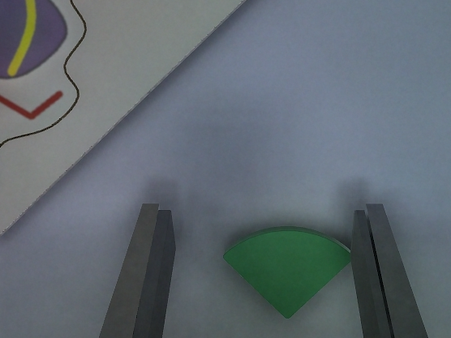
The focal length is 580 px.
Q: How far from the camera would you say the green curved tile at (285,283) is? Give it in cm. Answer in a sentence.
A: Looking through the camera, the green curved tile at (285,283) is about 15.8 centimetres away.
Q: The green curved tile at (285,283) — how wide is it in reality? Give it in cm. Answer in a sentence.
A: A gripper closing on the green curved tile at (285,283) needs an opening of about 2.3 centimetres.
